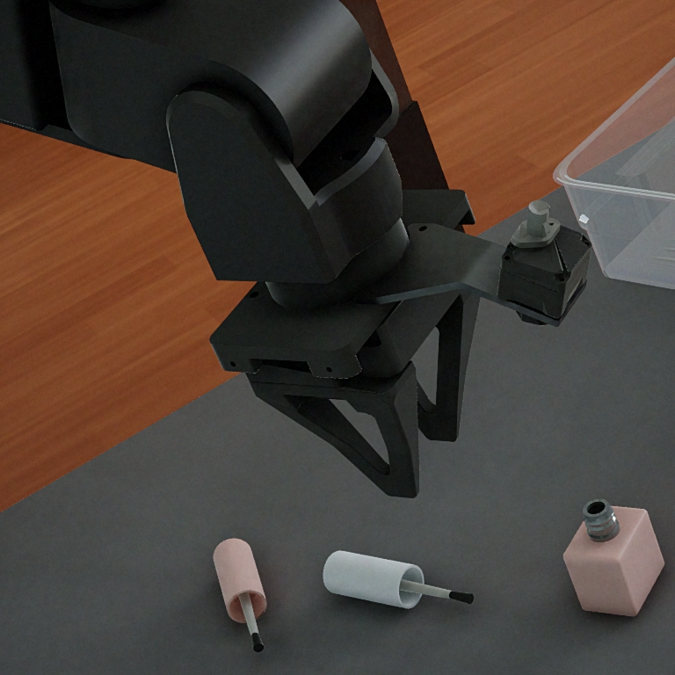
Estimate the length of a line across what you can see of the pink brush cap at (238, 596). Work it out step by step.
Actual size ≈ 1.7 cm
Opposite edges: (224, 601), (262, 590)
Apparent size = √((262 - 224)² + (601 - 590)²) = 40 px
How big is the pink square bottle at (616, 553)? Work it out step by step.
Actual size ≈ 4.5 cm
Opposite edges: (592, 611), (635, 508)
Apparent size = √((635 - 592)² + (611 - 508)²) = 112 px
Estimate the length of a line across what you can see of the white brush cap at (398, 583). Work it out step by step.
Actual size ≈ 1.8 cm
Opposite edges: (394, 605), (402, 562)
Apparent size = √((402 - 394)² + (605 - 562)²) = 44 px
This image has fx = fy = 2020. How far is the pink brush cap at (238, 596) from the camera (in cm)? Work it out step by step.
Depth = focal length · actual size / apparent size = 2020 · 1.7 / 40 = 85.8 cm
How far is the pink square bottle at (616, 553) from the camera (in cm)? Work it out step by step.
Depth = focal length · actual size / apparent size = 2020 · 4.5 / 112 = 81.2 cm
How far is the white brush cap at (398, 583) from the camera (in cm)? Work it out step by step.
Depth = focal length · actual size / apparent size = 2020 · 1.8 / 44 = 82.6 cm
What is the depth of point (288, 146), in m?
0.70
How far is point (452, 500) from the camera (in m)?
0.91
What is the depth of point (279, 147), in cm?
70.2
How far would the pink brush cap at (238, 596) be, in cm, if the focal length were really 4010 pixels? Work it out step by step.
Depth = focal length · actual size / apparent size = 4010 · 1.7 / 40 = 170.4 cm
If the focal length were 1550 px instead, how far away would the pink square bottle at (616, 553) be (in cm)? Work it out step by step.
Depth = focal length · actual size / apparent size = 1550 · 4.5 / 112 = 62.3 cm
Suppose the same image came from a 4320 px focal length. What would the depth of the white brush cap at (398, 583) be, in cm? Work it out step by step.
Depth = focal length · actual size / apparent size = 4320 · 1.8 / 44 = 176.7 cm
